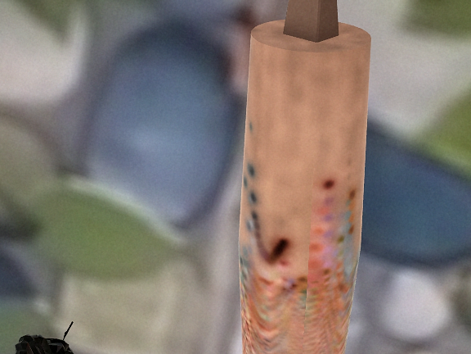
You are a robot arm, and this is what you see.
Along the gripper's forward direction, how far do the fingertips have left to the chisel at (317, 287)?
Answer:
40 millimetres
From the jaws, how far left or right is the chisel?
Answer:
right by 5 millimetres
Give the distance from the end effector fingertips to the point at (343, 251).
Answer:
44 millimetres
